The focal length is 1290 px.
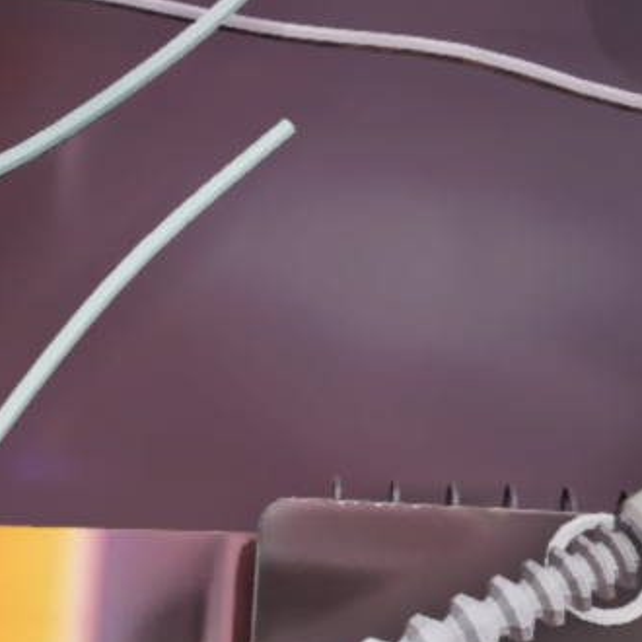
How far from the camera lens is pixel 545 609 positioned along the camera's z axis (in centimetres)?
17.9

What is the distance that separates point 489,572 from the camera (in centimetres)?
19.2

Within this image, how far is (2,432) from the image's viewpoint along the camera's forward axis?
21.3 centimetres

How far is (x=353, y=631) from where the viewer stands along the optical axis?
0.187 m

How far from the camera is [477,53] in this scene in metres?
0.248

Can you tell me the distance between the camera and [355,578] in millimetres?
191
